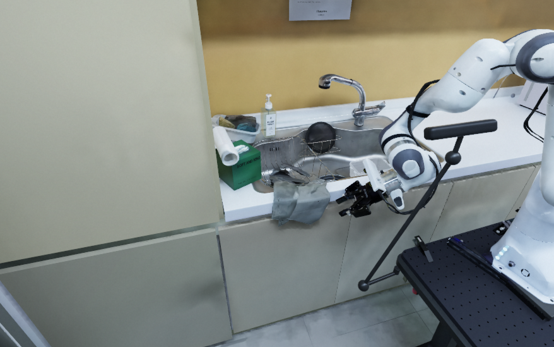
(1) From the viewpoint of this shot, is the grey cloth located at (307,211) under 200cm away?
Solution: Yes.
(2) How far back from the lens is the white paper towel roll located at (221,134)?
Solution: Approximately 109cm.
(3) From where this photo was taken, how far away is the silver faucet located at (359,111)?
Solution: Approximately 152cm.
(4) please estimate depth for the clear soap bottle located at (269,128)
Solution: Approximately 143cm.
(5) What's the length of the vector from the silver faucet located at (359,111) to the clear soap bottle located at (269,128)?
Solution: Approximately 48cm.
